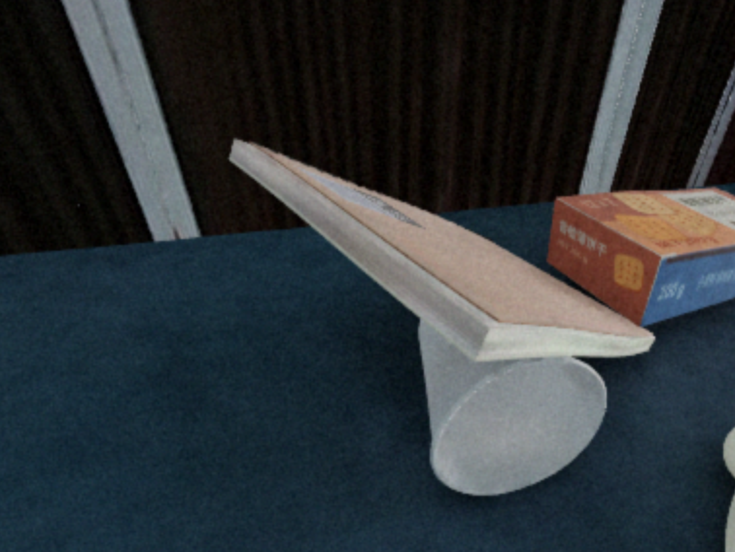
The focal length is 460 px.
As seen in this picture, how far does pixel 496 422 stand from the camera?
214mm

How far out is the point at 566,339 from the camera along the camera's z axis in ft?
0.485

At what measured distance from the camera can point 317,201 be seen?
18.1 cm

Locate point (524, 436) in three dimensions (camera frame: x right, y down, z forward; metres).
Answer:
(0.080, 0.079, 0.201)

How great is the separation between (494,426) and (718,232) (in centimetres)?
21.0

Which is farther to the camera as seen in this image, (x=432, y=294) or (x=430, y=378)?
(x=430, y=378)

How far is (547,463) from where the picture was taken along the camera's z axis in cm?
18.4

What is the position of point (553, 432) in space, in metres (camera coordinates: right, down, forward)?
(0.090, 0.074, 0.191)

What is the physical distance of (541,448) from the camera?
0.627 feet

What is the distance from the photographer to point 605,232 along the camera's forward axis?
0.854 ft

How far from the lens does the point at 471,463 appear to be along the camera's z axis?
0.192 meters

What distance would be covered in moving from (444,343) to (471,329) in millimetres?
85

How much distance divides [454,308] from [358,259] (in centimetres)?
4.6

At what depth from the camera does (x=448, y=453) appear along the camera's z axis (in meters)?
0.188
